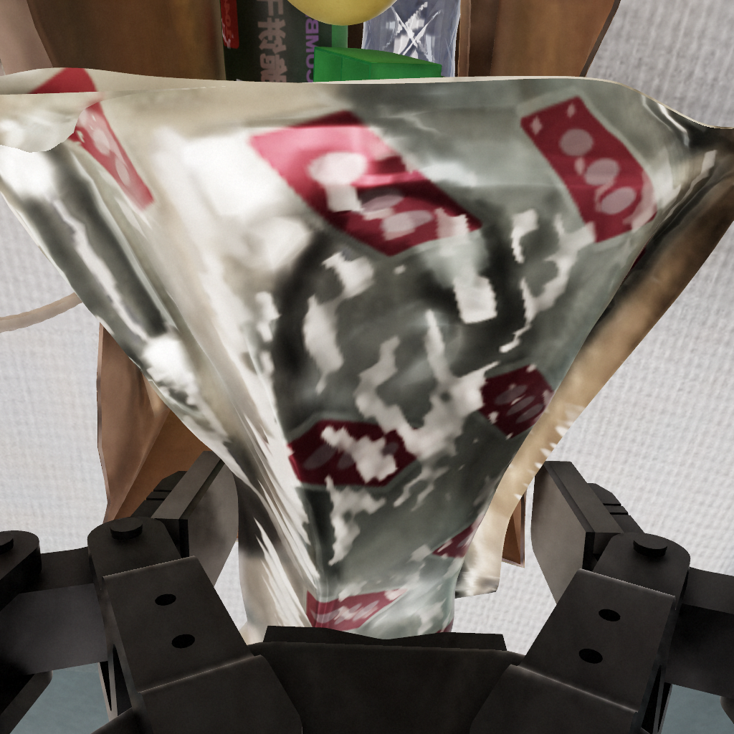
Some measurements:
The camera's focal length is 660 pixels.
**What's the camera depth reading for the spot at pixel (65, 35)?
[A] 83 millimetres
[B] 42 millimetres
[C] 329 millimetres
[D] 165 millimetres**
[D] 165 millimetres

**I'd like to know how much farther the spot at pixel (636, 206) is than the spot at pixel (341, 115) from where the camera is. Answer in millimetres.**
20 millimetres

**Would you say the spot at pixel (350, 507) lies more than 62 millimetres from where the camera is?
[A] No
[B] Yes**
[B] Yes

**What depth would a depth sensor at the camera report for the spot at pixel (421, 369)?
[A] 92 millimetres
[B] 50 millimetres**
[A] 92 millimetres

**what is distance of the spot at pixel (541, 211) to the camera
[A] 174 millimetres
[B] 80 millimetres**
[B] 80 millimetres

